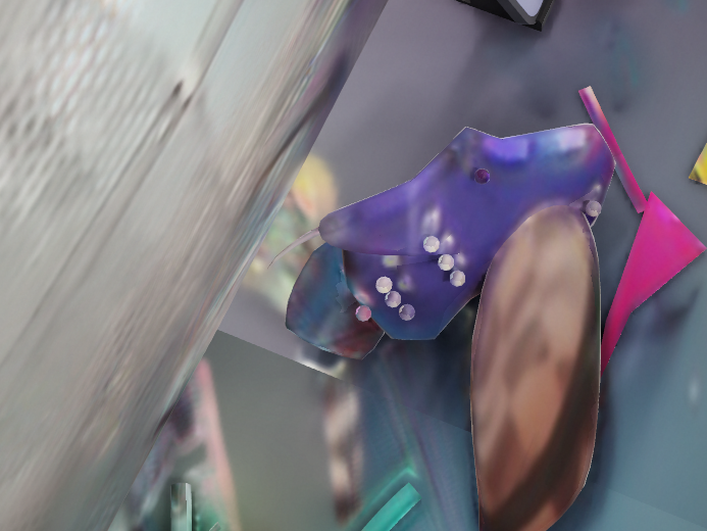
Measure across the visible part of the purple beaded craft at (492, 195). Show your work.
True span ≈ 16.5 cm
Opposite edges: (354, 295), (593, 124)
Span in pixels = √((593 − 354)² + (295 − 124)²) = 294 px
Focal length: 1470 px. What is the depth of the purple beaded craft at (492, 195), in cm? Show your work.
Distance from the camera = focal length × true span ÷ span in pixels = 1470 × 16.5 ÷ 294 = 82.5 cm
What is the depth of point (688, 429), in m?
0.823
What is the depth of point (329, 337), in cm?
82.3
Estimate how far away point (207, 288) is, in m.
0.813
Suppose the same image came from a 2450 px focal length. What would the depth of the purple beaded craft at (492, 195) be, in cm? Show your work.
Distance from the camera = focal length × true span ÷ span in pixels = 2450 × 16.5 ÷ 294 = 137.5 cm
